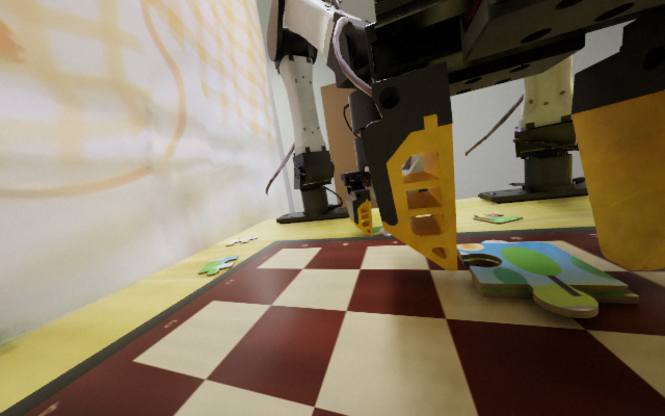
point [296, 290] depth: 4 in
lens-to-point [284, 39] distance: 16 in
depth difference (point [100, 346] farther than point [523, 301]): 3 in
